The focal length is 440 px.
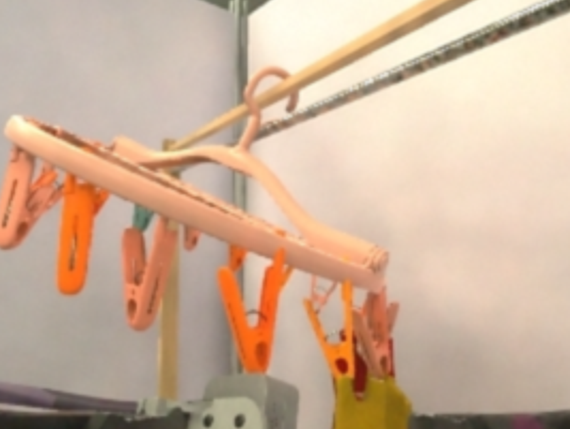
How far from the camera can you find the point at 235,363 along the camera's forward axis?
0.777 m

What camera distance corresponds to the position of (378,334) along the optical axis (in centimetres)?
34.3

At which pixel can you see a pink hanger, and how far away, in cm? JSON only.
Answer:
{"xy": [62, 152], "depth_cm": 25.1}

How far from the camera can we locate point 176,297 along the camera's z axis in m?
0.630

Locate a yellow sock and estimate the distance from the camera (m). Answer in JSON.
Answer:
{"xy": [357, 423], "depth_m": 0.275}

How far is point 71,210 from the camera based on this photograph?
0.247m

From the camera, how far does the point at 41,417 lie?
0.053 metres

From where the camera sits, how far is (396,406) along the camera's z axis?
31.3 centimetres

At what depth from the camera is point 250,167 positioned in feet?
1.260
